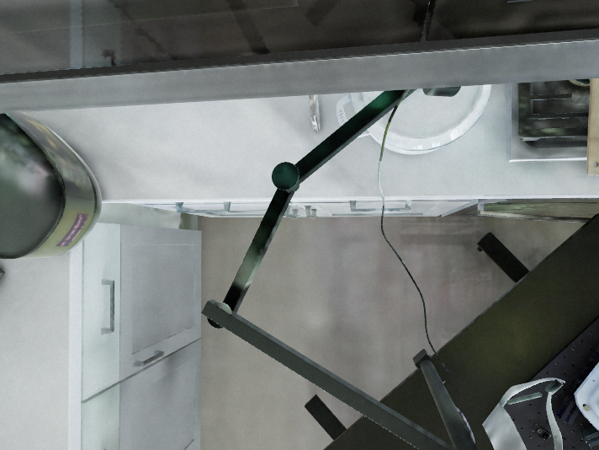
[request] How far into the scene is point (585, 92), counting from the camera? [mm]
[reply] 835 millimetres.
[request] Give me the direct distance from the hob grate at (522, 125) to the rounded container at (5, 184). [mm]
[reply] 977 millimetres.
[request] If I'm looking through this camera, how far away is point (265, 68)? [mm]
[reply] 332 millimetres.
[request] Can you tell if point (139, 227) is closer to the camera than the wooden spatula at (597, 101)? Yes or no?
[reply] No.
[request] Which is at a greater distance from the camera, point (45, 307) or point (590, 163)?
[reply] Point (45, 307).
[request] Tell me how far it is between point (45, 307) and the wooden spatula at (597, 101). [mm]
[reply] 1214 millimetres.
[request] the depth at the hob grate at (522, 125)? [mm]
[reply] 798 millimetres.
